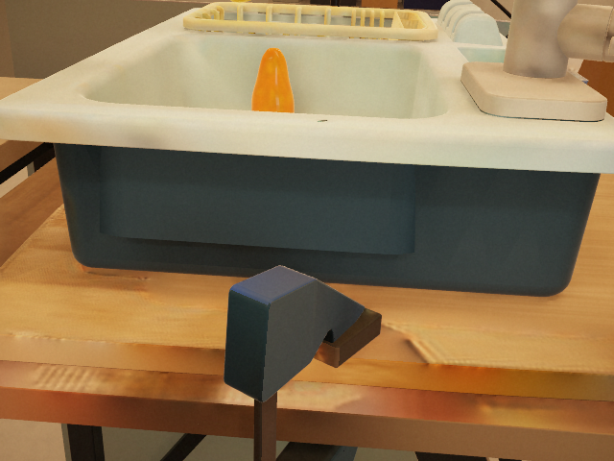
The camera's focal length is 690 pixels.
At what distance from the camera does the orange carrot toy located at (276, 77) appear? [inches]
17.2
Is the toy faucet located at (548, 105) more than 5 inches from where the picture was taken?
yes
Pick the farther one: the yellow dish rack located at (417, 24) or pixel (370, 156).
yellow dish rack located at (417, 24)
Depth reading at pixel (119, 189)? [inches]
11.8
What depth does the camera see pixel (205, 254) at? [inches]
12.4
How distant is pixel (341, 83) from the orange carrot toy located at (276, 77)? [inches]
2.3
